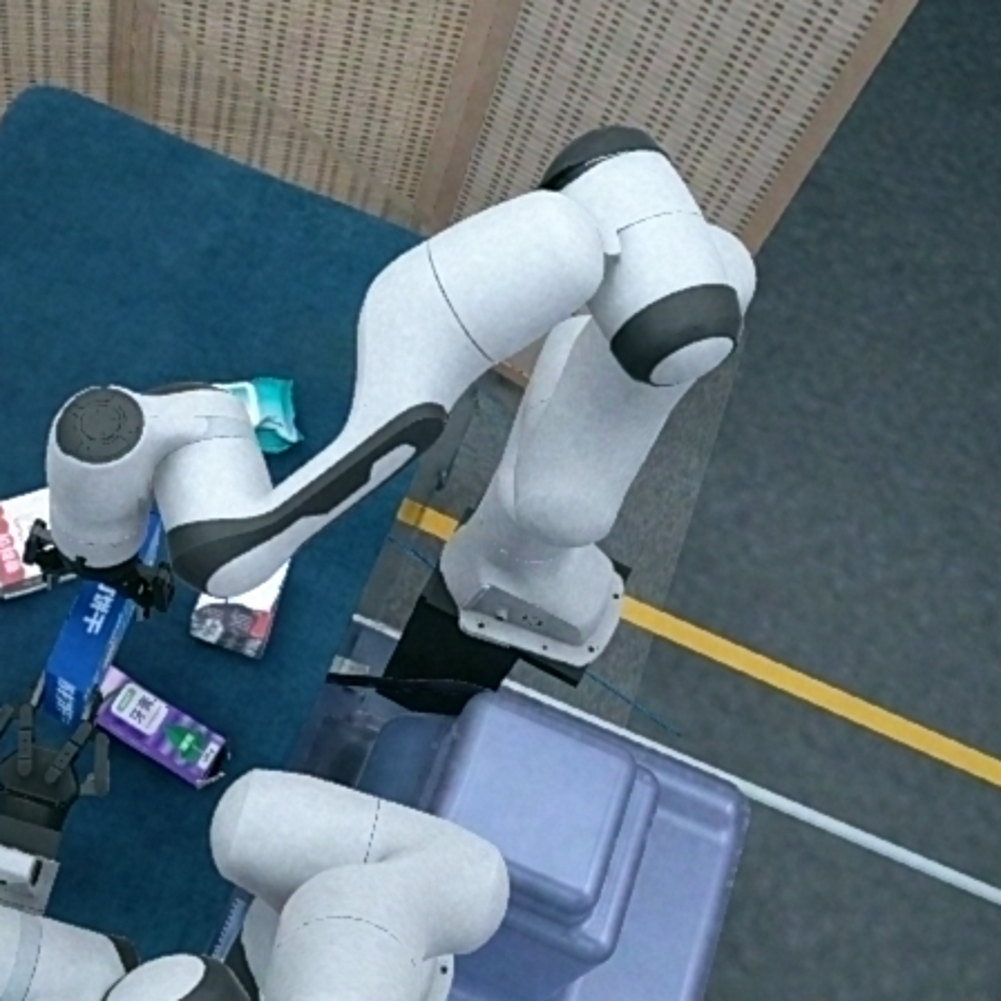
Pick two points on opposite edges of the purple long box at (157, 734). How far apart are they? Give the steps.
Physical size ≈ 6.1 cm
Opposite edges: (145, 755), (174, 707)
Size in the image = sqrt((174 - 145)^2 + (755 - 707)^2) = 56 px
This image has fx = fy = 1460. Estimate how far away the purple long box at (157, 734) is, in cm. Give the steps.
Distance from the camera = focal length * physical size / size in the image = 1460 * 6.1 / 56 = 159.0 cm
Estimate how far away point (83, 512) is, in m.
1.195
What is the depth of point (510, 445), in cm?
154.9
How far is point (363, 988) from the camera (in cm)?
96.9
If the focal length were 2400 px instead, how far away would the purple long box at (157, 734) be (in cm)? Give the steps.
Distance from the camera = focal length * physical size / size in the image = 2400 * 6.1 / 56 = 261.4 cm
